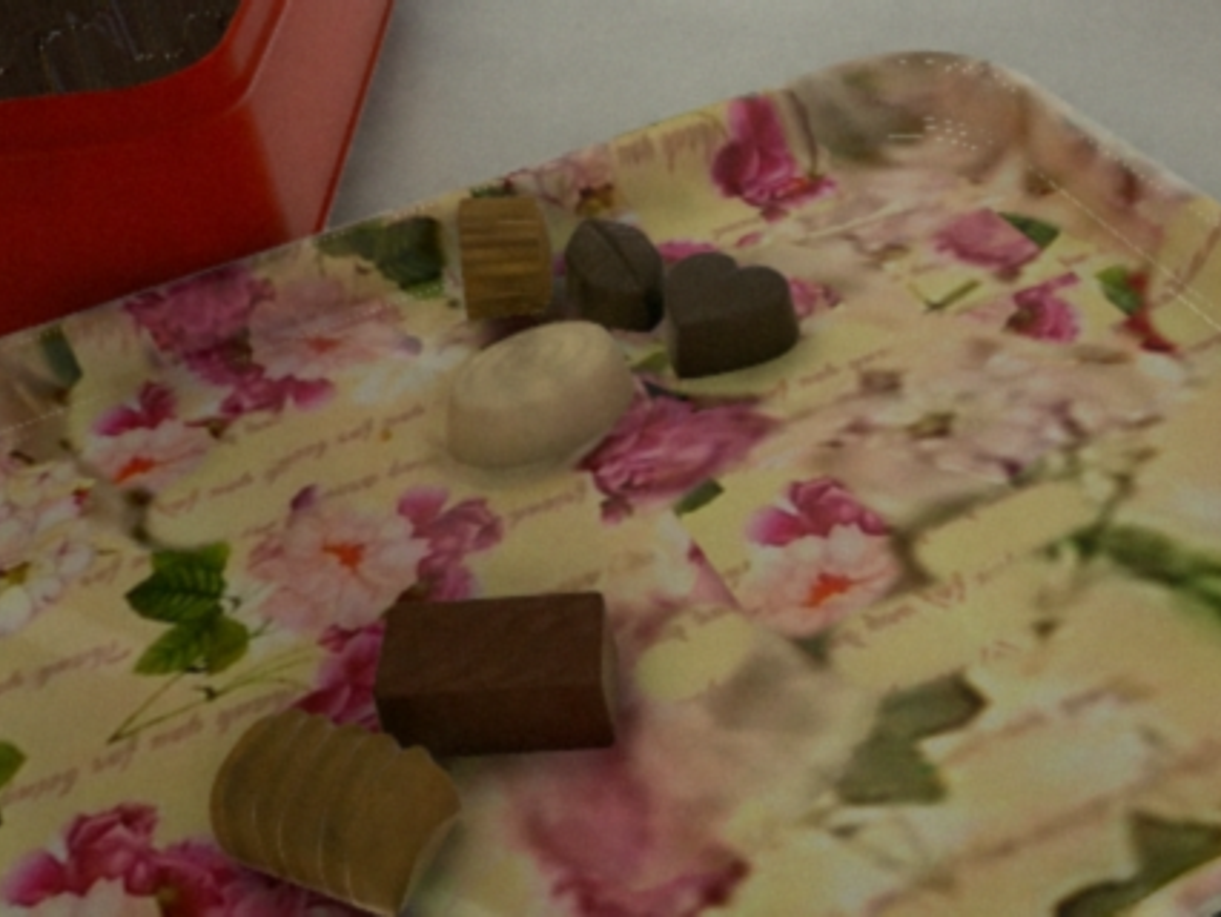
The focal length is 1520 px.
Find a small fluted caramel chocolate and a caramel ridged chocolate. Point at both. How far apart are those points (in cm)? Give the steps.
Small fluted caramel chocolate: pixel (491, 270), depth ≈ 30.6 cm
Caramel ridged chocolate: pixel (322, 806), depth ≈ 21.1 cm
Offset in the image plane ≈ 8.7 cm
Depth offset = 30.6 − 21.1 = 9.5 cm
Distance = √(offset in the image plane² + depth offset²) = √(8.7² + 9.5²) = 12.9 cm
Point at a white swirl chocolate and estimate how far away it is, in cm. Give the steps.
Pixel: (589, 388)
Edges: (444, 441), (621, 352)
Size in pixels = √((621 − 444)² + (441 − 352)²) = 198 px
True size ≈ 3.8 cm
Depth = focal length × true size ÷ size in pixels = 1520 × 3.8 ÷ 198 = 29.2 cm
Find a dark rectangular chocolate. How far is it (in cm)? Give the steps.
Pixel: (451, 671)
Edges: (373, 682), (618, 668)
Size in pixels = √((618 − 373)² + (682 − 668)²) = 245 px
True size ≈ 3.8 cm
Depth = focal length × true size ÷ size in pixels = 1520 × 3.8 ÷ 245 = 23.6 cm
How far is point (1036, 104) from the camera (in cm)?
33.5
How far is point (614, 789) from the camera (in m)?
0.226
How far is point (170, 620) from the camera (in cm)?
26.4
